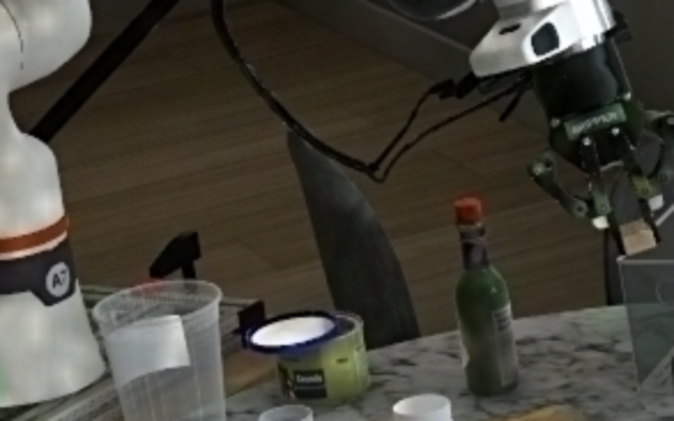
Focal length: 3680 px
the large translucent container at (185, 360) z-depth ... 11 feet
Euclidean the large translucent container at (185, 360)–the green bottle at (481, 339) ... 1 foot
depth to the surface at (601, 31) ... 10 feet
